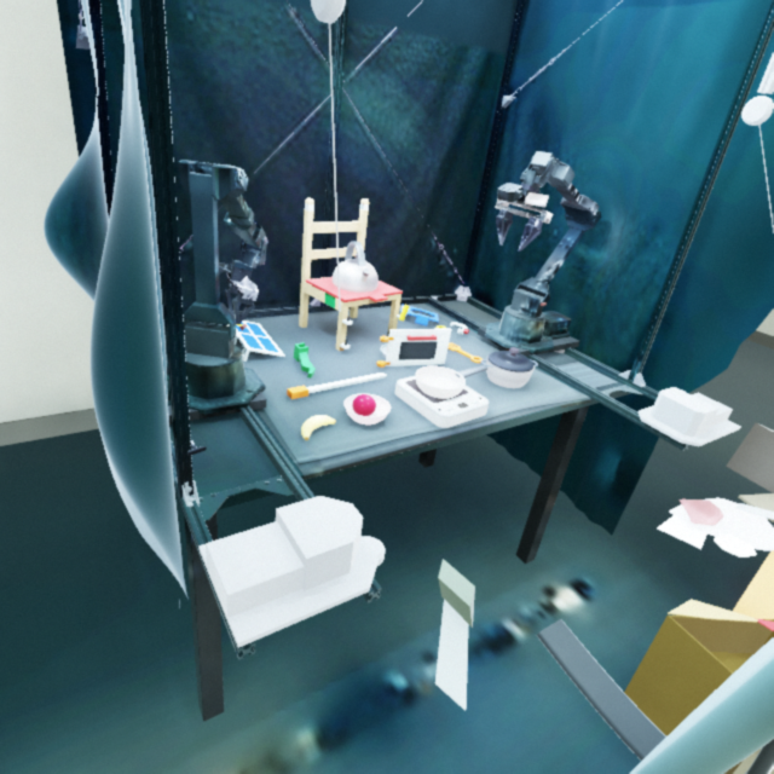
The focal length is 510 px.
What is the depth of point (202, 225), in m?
0.945
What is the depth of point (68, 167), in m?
1.757
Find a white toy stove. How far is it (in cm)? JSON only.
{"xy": [472, 409], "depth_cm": 114.2}
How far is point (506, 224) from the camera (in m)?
1.359
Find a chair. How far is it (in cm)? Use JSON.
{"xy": [321, 293], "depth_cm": 140.4}
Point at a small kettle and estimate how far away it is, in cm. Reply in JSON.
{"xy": [352, 277], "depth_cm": 138.3}
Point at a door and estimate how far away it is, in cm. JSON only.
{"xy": [398, 340], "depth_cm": 132.6}
